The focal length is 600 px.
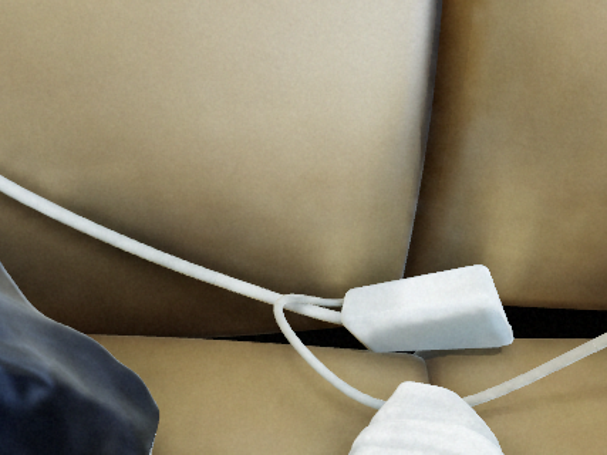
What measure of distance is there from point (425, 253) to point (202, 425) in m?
0.147

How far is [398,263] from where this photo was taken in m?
0.322

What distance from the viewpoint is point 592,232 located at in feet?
0.941

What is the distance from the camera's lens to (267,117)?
25.9 centimetres

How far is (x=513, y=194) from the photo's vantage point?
28.1 cm

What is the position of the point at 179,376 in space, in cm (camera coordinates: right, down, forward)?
(-5.6, 6.7, 27.2)

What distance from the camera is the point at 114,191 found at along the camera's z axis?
27.1cm

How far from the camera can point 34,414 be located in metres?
0.169

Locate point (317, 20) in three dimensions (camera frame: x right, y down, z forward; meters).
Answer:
(0.006, -0.085, 0.245)

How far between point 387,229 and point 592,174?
9.7 centimetres

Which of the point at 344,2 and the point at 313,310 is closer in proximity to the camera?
the point at 344,2

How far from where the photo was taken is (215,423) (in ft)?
0.795

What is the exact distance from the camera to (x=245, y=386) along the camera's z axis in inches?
10.51

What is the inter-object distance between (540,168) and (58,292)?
0.247 meters

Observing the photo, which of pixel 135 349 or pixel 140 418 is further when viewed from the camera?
pixel 135 349

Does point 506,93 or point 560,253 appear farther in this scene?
point 560,253

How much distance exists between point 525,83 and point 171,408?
0.660 feet
